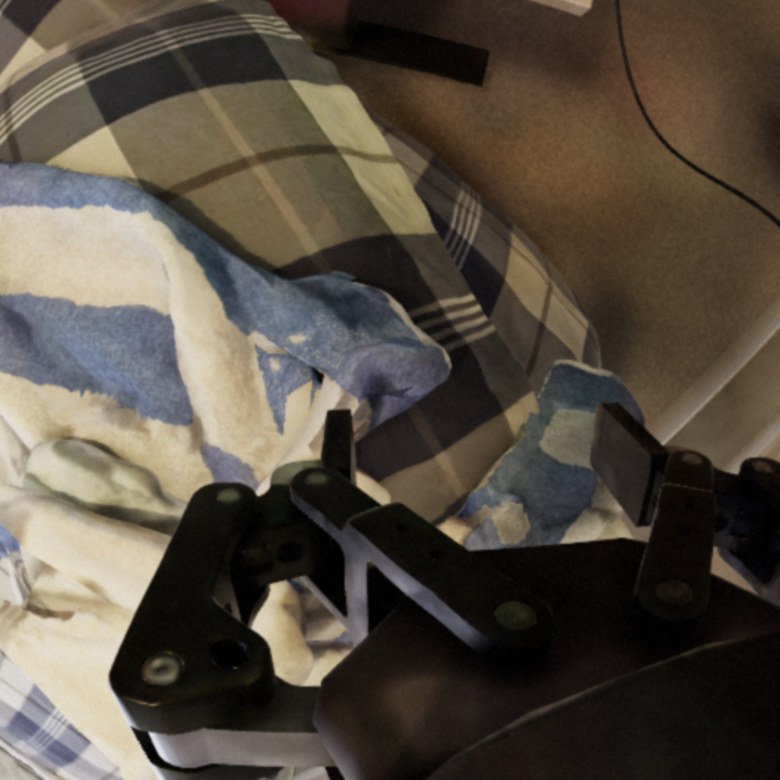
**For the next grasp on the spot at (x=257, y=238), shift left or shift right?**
left

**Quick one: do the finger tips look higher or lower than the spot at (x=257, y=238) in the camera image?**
lower

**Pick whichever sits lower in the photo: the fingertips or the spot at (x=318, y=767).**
the spot at (x=318, y=767)

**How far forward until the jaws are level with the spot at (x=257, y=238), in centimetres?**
21.1

